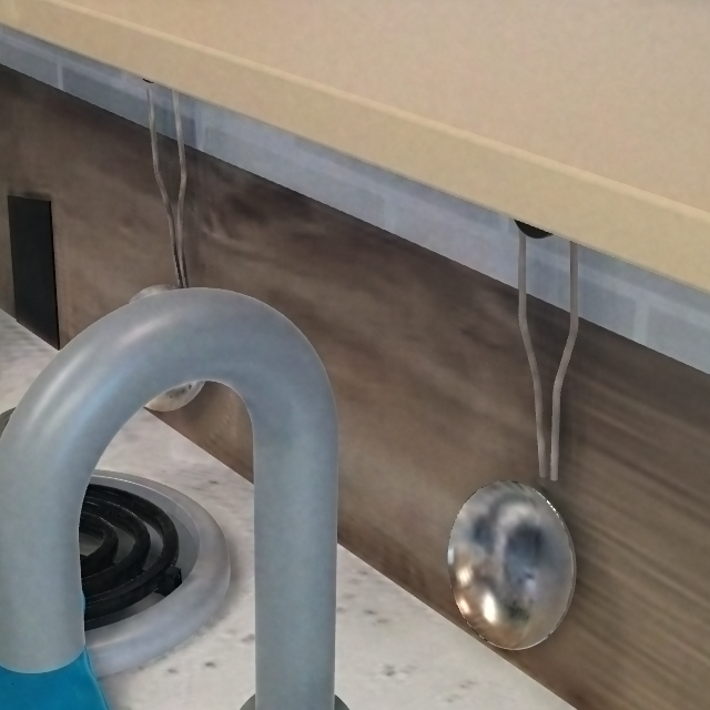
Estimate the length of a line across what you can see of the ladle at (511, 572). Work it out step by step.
Physical size ≈ 5.2 cm
Edges: (511, 480), (511, 649)
Size in pixels = 649 - 480 = 169 px
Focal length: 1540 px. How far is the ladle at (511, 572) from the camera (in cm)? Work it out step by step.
Distance from the camera = focal length * physical size / size in pixels = 1540 * 5.2 / 169 = 47.4 cm
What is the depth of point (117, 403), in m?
0.296
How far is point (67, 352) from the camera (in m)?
0.298
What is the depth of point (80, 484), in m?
0.297
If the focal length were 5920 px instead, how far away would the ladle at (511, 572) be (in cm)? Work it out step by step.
Distance from the camera = focal length * physical size / size in pixels = 5920 * 5.2 / 169 = 182.2 cm
